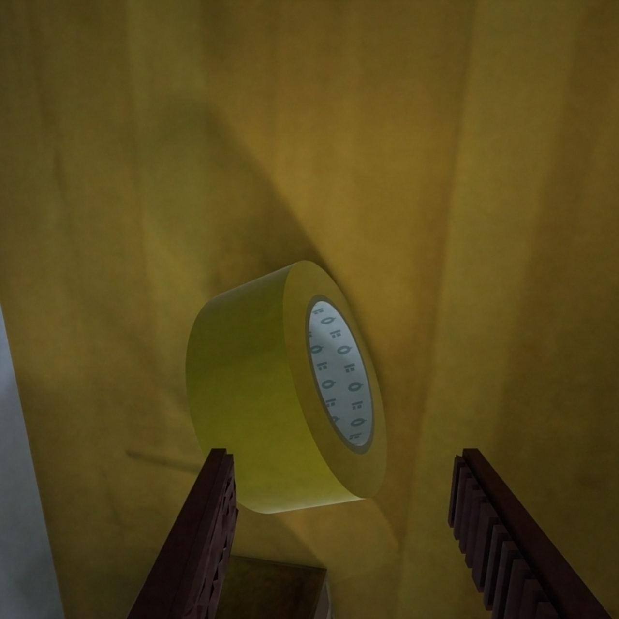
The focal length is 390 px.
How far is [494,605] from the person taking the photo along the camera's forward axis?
0.08m

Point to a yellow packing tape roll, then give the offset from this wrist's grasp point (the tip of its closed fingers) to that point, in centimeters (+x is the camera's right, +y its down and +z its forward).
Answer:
(286, 441), offset (-1.8, 0.4, 4.8)

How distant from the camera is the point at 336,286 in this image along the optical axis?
0.798 feet

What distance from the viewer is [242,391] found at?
158mm

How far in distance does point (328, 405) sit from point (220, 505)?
0.528 ft

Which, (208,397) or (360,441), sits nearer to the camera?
(208,397)

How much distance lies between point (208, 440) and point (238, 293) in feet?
0.22

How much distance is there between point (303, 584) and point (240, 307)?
0.860ft

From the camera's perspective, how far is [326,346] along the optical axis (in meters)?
0.25

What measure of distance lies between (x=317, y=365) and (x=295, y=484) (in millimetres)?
96

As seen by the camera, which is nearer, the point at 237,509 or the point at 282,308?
the point at 237,509

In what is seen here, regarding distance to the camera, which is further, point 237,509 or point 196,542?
point 237,509

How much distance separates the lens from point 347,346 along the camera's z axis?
0.24 meters

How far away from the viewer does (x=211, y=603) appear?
0.08m

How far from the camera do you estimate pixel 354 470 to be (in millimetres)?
174

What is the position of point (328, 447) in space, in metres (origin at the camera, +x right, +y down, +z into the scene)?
(0.008, 0.056, 0.158)

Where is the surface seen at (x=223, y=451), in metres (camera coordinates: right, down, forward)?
(-0.022, 0.037, 0.101)

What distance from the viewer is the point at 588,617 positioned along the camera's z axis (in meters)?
0.06
